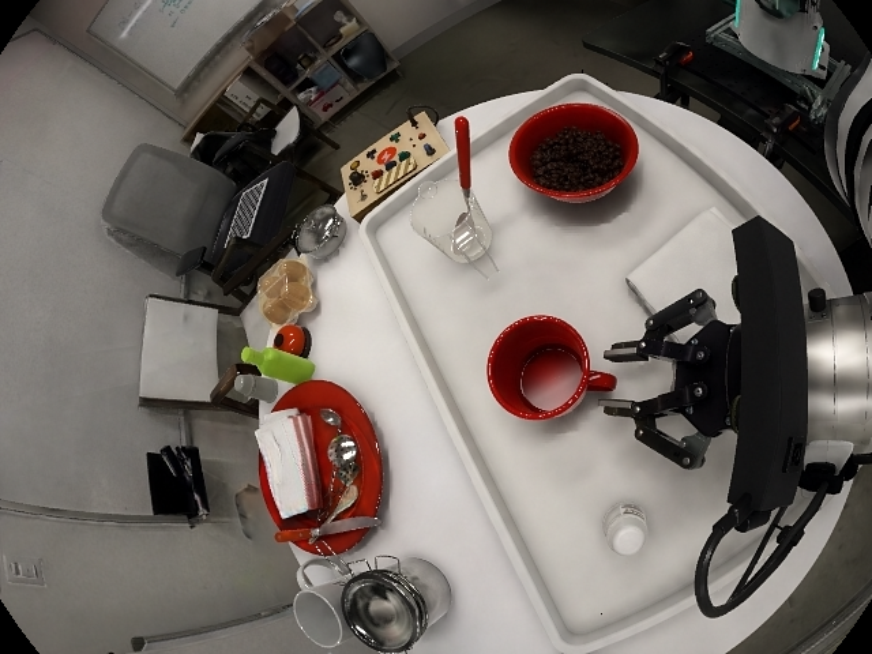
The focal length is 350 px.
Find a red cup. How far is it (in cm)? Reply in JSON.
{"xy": [552, 384], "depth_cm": 35.6}
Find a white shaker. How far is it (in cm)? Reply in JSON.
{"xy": [631, 537], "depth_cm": 21.8}
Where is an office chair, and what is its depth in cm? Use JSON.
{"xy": [162, 217], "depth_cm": 117.0}
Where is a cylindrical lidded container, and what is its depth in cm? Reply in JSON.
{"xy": [412, 574], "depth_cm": 31.9}
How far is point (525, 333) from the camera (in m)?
0.327
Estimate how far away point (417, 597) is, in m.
0.286
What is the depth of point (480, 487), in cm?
33.5
